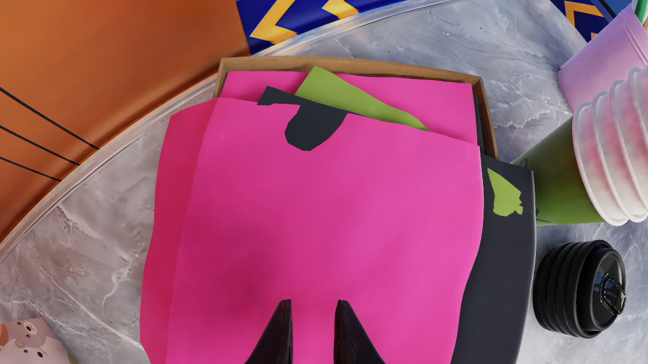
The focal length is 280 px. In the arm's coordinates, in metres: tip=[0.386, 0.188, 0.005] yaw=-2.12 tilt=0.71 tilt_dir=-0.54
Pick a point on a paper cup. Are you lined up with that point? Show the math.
Paper cup: pixel (629, 133)
Going straight down, the gripper lands at: (313, 298)
Offset right in the picture ≈ 0.159 m
Offset up in the picture ≈ 0.074 m
Picture right, in the arm's axes = (cos(yaw), sin(yaw)) = (cos(-2.12), sin(-2.12)) = (-0.522, -0.853)
Picture up, in the arm's axes = (-sin(yaw), cos(yaw)) = (0.853, -0.522)
Move = offset right × picture right + offset up × picture up = 0.159 × (-0.522, -0.853) + 0.074 × (0.853, -0.522) = (-0.020, -0.174) m
Goal = tip + move = (0.386, 0.188) + (-0.020, -0.174) = (0.366, 0.014) m
Distance to move = √((-0.020)² + (-0.174)²) = 0.175 m
Lined up (within 0.02 m)? 0.175 ≥ 0.02, so no
